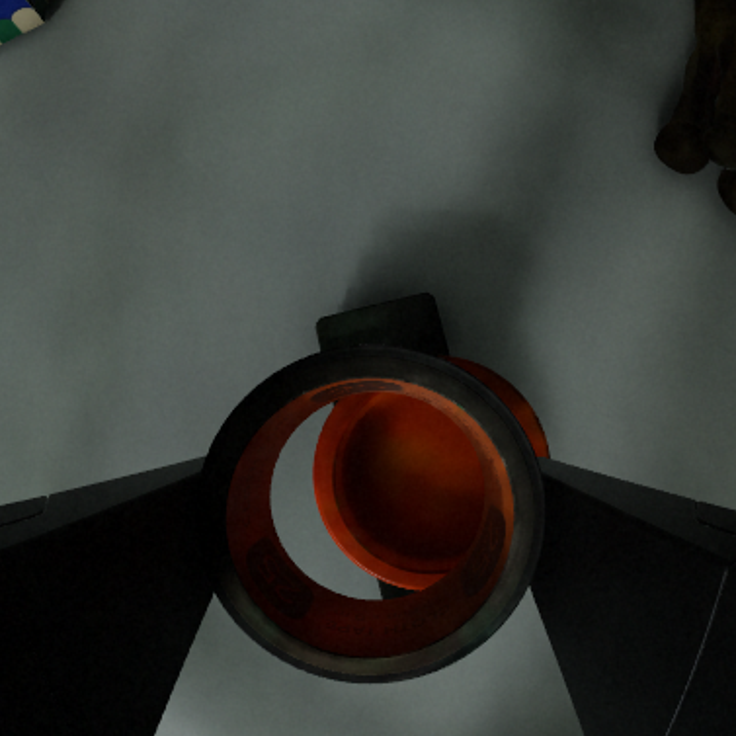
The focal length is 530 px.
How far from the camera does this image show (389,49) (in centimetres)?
26.0

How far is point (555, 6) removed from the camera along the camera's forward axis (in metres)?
0.260

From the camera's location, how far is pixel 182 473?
0.068 m

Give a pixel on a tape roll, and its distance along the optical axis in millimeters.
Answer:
(383, 653), 65 millimeters

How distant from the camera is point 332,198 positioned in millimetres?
251

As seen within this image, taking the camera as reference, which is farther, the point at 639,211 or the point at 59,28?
the point at 59,28

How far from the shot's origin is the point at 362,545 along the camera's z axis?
0.105 m

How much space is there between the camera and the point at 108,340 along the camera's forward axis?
0.818 ft

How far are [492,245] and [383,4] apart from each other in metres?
0.165

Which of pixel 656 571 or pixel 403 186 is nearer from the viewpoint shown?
pixel 656 571

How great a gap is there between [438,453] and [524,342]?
0.140m

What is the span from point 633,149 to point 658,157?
0.58 inches

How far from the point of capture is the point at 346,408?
108mm

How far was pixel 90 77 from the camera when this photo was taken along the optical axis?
0.270 metres

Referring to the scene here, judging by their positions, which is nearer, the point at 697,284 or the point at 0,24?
the point at 697,284

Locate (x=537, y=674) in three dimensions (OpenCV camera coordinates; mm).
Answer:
(81, 150, 221)

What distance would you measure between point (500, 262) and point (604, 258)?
54mm

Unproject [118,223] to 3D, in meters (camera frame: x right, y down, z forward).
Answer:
(-0.134, -0.076, 0.256)
